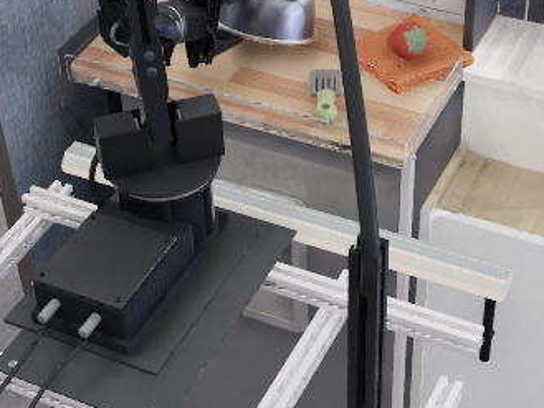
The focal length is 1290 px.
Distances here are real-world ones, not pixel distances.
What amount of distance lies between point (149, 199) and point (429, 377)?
1.885ft

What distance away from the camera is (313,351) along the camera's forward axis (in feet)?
3.645

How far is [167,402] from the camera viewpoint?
104.4 centimetres

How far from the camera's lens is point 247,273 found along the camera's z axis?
45.37 inches

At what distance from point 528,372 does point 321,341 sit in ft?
1.435

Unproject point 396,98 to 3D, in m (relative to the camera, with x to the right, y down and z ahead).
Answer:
(0.130, -0.111, 1.350)

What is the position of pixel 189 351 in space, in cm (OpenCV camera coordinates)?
(-6.9, 12.3, 108.5)

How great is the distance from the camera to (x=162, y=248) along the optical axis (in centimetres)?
109.7

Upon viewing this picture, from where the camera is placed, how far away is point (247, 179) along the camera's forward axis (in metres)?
1.421

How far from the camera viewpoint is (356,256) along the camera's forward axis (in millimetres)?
798

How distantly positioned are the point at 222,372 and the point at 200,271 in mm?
536

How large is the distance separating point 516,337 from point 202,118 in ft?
1.727

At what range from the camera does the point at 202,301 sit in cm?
112.3

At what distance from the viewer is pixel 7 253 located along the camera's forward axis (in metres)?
1.216
